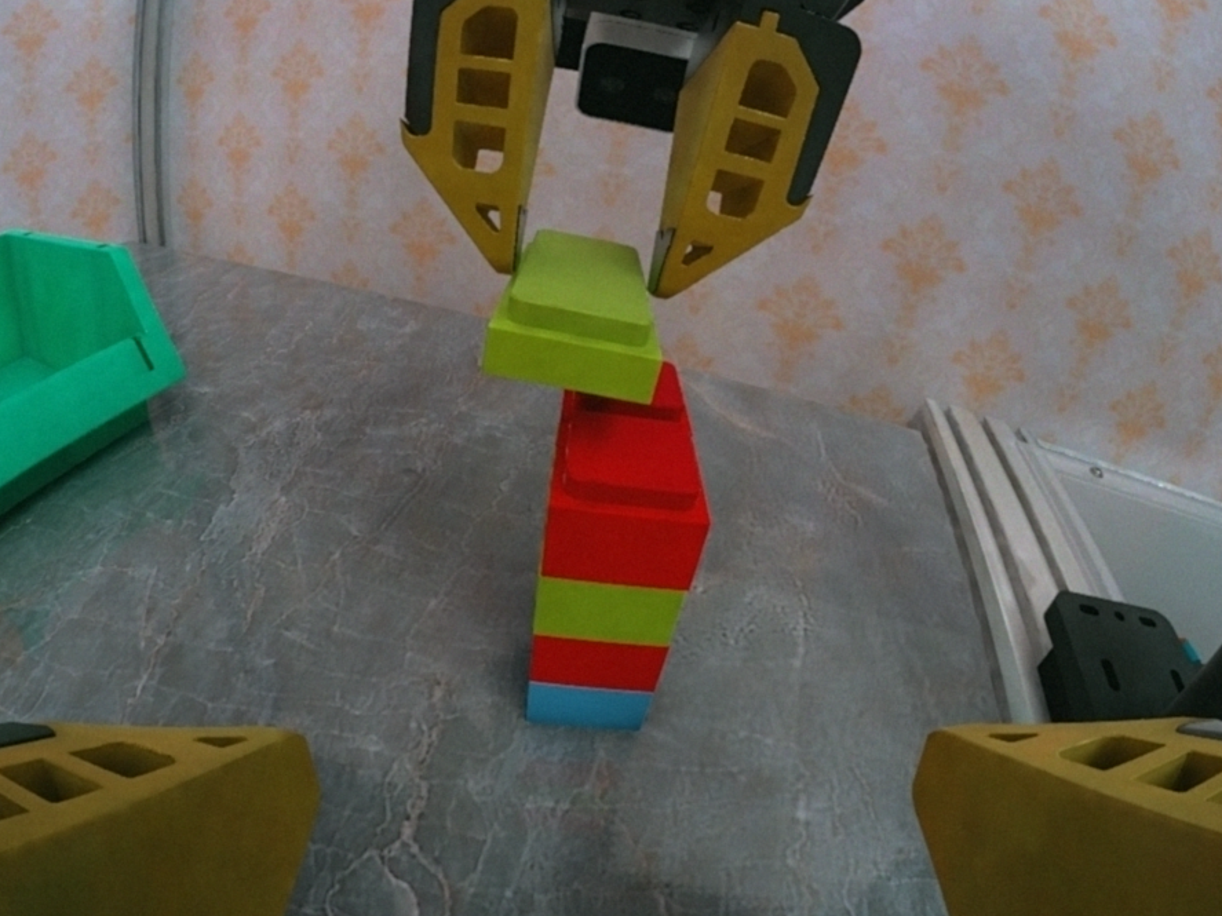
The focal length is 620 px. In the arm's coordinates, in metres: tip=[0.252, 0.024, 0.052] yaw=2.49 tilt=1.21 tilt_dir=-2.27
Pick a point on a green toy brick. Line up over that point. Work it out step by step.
Green toy brick: at (608, 623)
Where the gripper would land: (569, 894)
Offset right in the image ≈ 0.002 m
Offset up in the image ≈ 0.048 m
Image right, in the arm's axes = (cos(yaw), sin(yaw)) = (cos(2.49), sin(2.49)) = (-0.795, 0.606)
Image up, in the arm's axes = (-sin(yaw), cos(yaw)) = (-0.606, -0.795)
Move = offset right · image right + offset up · image up = 0.002 · (-0.795, 0.606) + 0.048 · (-0.606, -0.795) = (-0.031, -0.037) m
New position = tip + move = (0.252, 0.024) + (-0.031, -0.037) = (0.221, -0.013) m
Length of the move = √((-0.031)² + (-0.037)²) = 0.048 m
Lined up already (within 0.02 m)? 0.048 ≥ 0.02, so no
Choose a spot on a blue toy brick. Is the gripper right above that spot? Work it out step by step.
Blue toy brick: at (611, 714)
Where the gripper would land: (569, 894)
Offset right in the image ≈ 0.009 m
Offset up in the image ≈ 0.048 m
Image right, in the arm's axes = (cos(yaw), sin(yaw)) = (cos(2.49), sin(2.49)) = (-0.795, 0.606)
Image up, in the arm's axes = (-sin(yaw), cos(yaw)) = (-0.606, -0.795)
Move = offset right · image right + offset up · image up = 0.009 · (-0.795, 0.606) + 0.048 · (-0.606, -0.795) = (-0.036, -0.033) m
New position = tip + move = (0.252, 0.024) + (-0.036, -0.033) = (0.216, -0.009) m
Length of the move = √((-0.036)² + (-0.033)²) = 0.049 m
Lined up (within 0.02 m)? 0.049 ≥ 0.02, so no
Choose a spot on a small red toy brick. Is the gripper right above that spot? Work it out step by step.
Small red toy brick: at (609, 524)
Where the gripper would land: (569, 894)
Offset right in the image ≈ -0.002 m
Offset up in the image ≈ 0.047 m
Image right, in the arm's axes = (cos(yaw), sin(yaw)) = (cos(2.49), sin(2.49)) = (-0.795, 0.606)
Image up, in the arm's axes = (-sin(yaw), cos(yaw)) = (-0.606, -0.795)
Move = offset right · image right + offset up · image up = -0.002 · (-0.795, 0.606) + 0.047 · (-0.606, -0.795) = (-0.027, -0.039) m
New position = tip + move = (0.252, 0.024) + (-0.027, -0.039) = (0.225, -0.015) m
Length of the move = √((-0.027)² + (-0.039)²) = 0.047 m
Lined up (within 0.02 m)? 0.047 ≥ 0.02, so no
